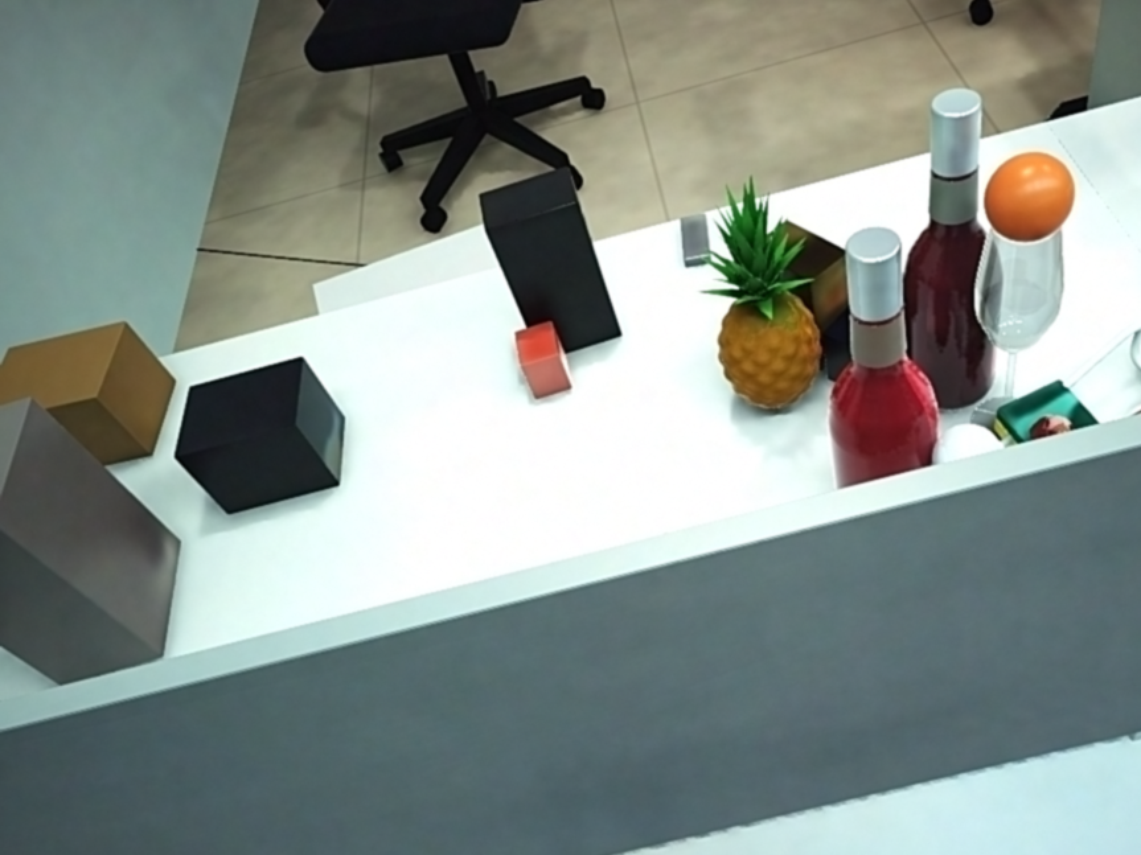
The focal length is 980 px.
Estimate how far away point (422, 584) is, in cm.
88.2
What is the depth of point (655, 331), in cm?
102.3
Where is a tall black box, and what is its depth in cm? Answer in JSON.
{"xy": [516, 229], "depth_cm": 90.2}
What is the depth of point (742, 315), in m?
0.839
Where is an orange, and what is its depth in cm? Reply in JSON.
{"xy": [1030, 206], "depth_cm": 65.2}
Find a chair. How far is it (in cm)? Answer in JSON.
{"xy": [364, 37], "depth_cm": 218.1}
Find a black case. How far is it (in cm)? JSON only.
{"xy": [222, 431], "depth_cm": 92.1}
